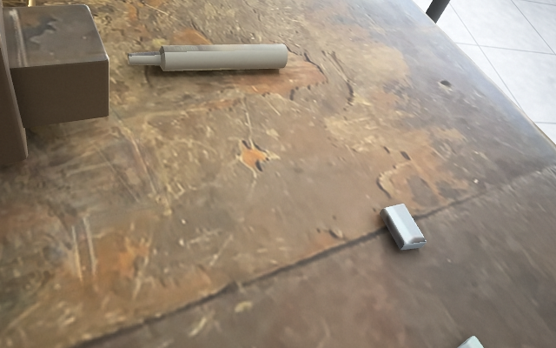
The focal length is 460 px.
estimated depth of the small whitish block @ <402, 225>: 28.6 centimeters
estimated depth of the light grey cylinder @ <254, 55>: 33.6 centimeters
estimated depth of point <102, 47>: 23.3 centimeters
estimated depth of point <393, 234>: 28.5 centimeters
estimated depth of point <247, 50>: 33.4 centimeters
estimated depth of point <89, 71>: 23.0 centimeters
farther from camera (point <107, 59> vs point <395, 224>): Point <395, 224>
